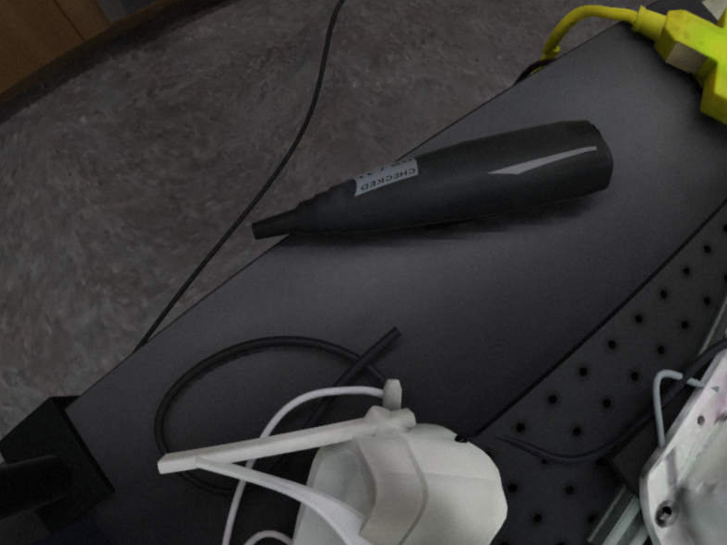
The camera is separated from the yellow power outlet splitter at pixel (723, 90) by 12 in.
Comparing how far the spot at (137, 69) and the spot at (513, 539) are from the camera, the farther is the spot at (137, 69).
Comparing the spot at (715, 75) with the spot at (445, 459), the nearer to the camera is the spot at (445, 459).
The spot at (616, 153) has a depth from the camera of 13 in.
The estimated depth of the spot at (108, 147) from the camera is 45 in.
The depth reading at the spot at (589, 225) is 13 in.
